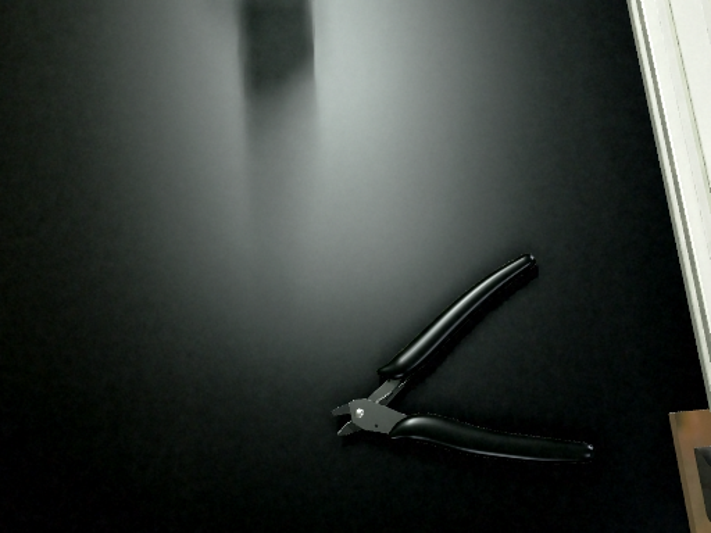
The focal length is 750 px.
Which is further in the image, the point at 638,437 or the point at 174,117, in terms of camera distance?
the point at 174,117

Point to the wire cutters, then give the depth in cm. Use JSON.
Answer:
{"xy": [417, 429], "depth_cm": 33.5}

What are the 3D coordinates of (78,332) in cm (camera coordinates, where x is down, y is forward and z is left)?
(3.3, 37.2, 13.8)

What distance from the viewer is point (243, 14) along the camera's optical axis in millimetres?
402

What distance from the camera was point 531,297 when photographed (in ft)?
1.15

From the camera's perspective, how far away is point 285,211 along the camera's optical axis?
0.37 metres

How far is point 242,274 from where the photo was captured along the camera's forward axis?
1.213 feet

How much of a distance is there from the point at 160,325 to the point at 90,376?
0.04 meters

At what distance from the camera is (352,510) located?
0.34 metres

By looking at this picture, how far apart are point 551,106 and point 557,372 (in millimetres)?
132

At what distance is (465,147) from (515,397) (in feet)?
0.41

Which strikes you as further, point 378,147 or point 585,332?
point 378,147

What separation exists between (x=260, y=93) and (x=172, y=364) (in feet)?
0.48

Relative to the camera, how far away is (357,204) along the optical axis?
37.1cm

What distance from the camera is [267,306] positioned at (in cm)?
36.5

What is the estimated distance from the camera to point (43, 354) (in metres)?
0.37

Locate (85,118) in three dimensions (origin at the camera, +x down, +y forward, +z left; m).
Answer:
(-0.079, 0.399, 0.144)

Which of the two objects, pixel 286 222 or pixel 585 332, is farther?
pixel 286 222
